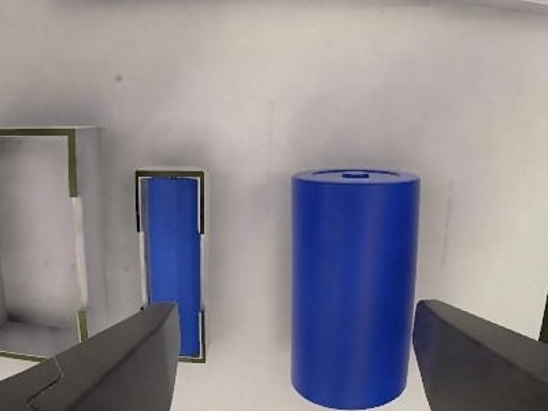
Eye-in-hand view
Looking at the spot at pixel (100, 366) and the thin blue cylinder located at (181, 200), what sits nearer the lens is the spot at pixel (100, 366).
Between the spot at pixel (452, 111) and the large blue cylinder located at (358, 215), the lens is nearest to the large blue cylinder located at (358, 215).
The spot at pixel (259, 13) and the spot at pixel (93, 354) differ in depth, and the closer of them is the spot at pixel (93, 354).
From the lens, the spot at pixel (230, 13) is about 5.1 in away.
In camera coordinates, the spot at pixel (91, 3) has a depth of 5.0 in.
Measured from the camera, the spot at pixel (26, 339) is 5.3 in away.
